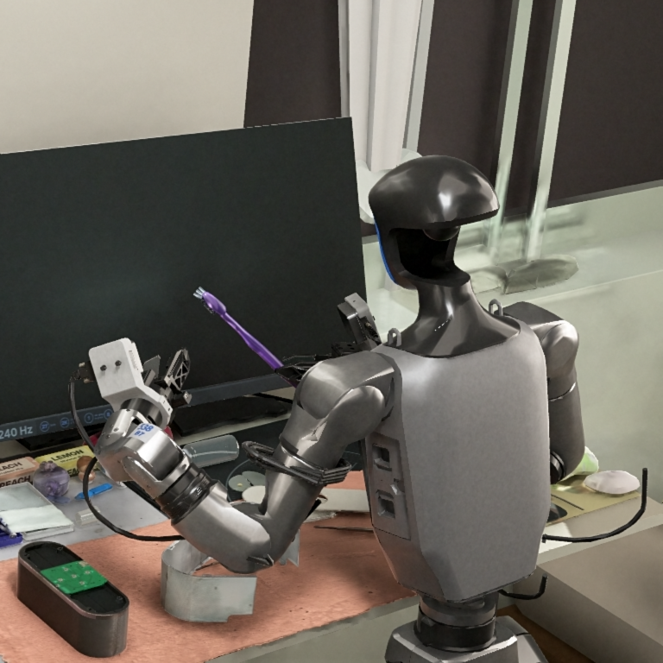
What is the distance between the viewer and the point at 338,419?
2.321 meters

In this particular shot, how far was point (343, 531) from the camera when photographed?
8.958ft

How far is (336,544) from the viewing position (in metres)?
2.698

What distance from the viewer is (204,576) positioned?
247.6 centimetres

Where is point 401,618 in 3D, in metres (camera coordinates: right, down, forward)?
(0.112, 0.458, 3.521)

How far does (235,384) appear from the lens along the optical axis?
2.755 m

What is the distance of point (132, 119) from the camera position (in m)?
2.822

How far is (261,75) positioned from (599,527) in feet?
2.713

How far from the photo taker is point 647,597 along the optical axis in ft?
11.414

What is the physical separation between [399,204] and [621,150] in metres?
1.417

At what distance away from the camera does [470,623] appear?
246.7 centimetres

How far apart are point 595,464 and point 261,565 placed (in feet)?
2.282

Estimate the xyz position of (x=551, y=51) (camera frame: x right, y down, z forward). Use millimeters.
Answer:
(343, -438, 3452)

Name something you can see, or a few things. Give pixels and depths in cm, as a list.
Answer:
- clear spray bottle [222,447]: 285.4 cm
- purple round jar [47,476]: 273.4 cm
- purple toothbrush [206,300]: 252.3 cm
- white folded cloth [22,520]: 265.1 cm

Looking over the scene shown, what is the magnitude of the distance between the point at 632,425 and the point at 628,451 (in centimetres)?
5.0

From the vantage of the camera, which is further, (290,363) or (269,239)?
(269,239)

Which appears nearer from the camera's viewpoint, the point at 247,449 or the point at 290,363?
the point at 247,449

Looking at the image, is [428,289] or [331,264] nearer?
[428,289]
